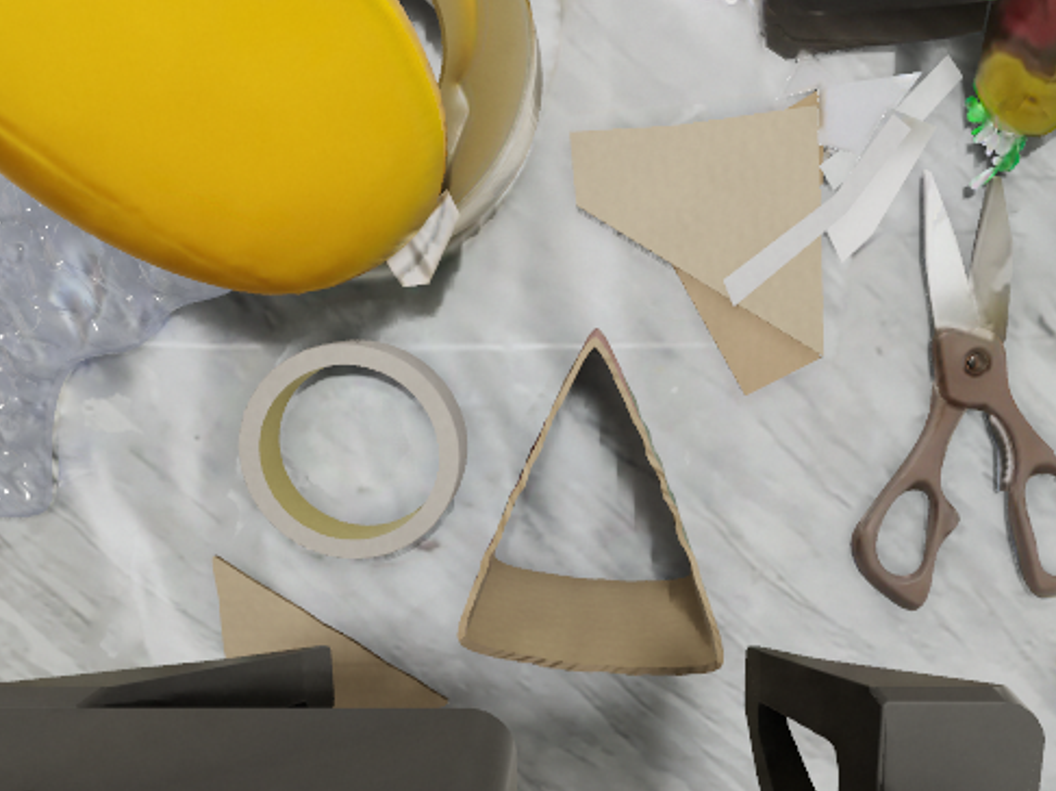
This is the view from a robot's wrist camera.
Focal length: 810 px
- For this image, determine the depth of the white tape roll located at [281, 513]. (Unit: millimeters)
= 352
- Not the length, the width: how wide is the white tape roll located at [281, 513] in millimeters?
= 97
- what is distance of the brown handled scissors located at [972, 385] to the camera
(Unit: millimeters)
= 360
